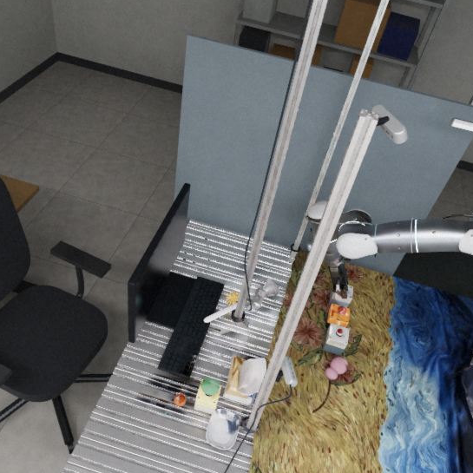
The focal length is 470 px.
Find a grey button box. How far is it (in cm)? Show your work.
Location: (337, 338)
Opposite edges: (331, 353), (340, 326)
Size in the image = sqrt((340 - 331)^2 + (353 - 326)^2) = 28 px
True size ≈ 10.8 cm
Distance from the camera = focal length * true size / size in the image = 470 * 10.8 / 28 = 181.3 cm
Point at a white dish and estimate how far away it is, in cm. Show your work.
Location: (225, 418)
Opposite edges: (216, 447), (229, 410)
Size in the image = sqrt((229 - 216)^2 + (447 - 410)^2) = 39 px
True size ≈ 12.3 cm
Distance from the camera = focal length * true size / size in the image = 470 * 12.3 / 39 = 148.2 cm
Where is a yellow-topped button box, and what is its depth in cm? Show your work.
Location: (201, 404)
Opposite edges: (203, 412), (212, 378)
Size in the image = sqrt((212 - 203)^2 + (412 - 378)^2) = 35 px
True size ≈ 11.9 cm
Distance from the camera = focal length * true size / size in the image = 470 * 11.9 / 35 = 159.8 cm
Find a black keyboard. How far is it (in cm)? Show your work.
Location: (191, 324)
Opposite edges: (177, 321), (206, 332)
Size in the image = sqrt((206 - 177)^2 + (332 - 321)^2) = 31 px
True size ≈ 11.5 cm
Distance from the camera = focal length * true size / size in the image = 470 * 11.5 / 31 = 174.4 cm
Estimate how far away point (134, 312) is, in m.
1.525
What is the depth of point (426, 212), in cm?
191.9
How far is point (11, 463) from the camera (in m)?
2.052
